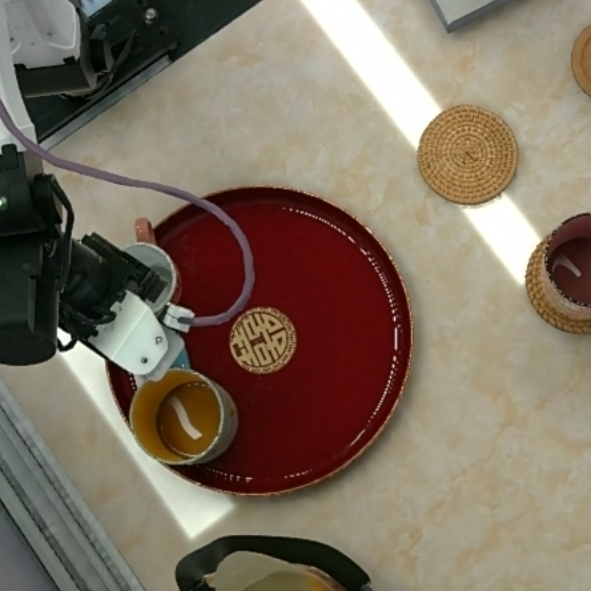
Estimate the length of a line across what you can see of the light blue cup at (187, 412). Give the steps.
Physical size: about 9.0 cm
Endpoints: (145, 452), (218, 384)
Size in the image = sqrt((218 - 145)^2 + (452 - 384)^2) = 100 px
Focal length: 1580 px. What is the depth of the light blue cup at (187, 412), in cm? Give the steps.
Depth = focal length * physical size / size in the image = 1580 * 9.0 / 100 = 142.2 cm
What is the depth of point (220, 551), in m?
1.36
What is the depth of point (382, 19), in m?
1.61
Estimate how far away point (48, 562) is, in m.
1.56
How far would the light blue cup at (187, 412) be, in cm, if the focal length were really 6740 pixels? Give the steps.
Depth = focal length * physical size / size in the image = 6740 * 9.0 / 100 = 606.6 cm
